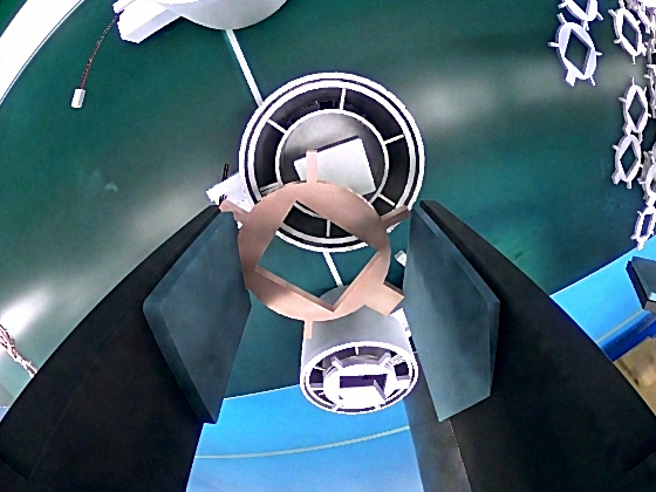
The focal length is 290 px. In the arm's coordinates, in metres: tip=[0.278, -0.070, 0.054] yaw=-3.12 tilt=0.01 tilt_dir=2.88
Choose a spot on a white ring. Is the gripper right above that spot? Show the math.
White ring: pixel (568, 79)
Where the gripper would land: (323, 204)
Gap right in the picture ≈ 0.146 m
Gap up in the picture ≈ 0.074 m
Picture right, in the arm's axes = (cos(yaw), sin(yaw)) = (cos(-3.12), sin(-3.12)) = (-1.000, -0.022)
Picture up, in the arm's axes = (-sin(yaw), cos(yaw)) = (0.022, -1.000)
Move = gap right × picture right + gap up × picture up = 0.146 × (-1.000, -0.022) + 0.074 × (0.022, -1.000) = (-0.144, -0.077) m
Goal = tip + move = (0.278, -0.070) + (-0.144, -0.077) = (0.134, -0.147) m
Length of the move = √((-0.144)² + (-0.077)²) = 0.163 m
Lined up (within 0.02 m)? 0.163 ≥ 0.02, so no
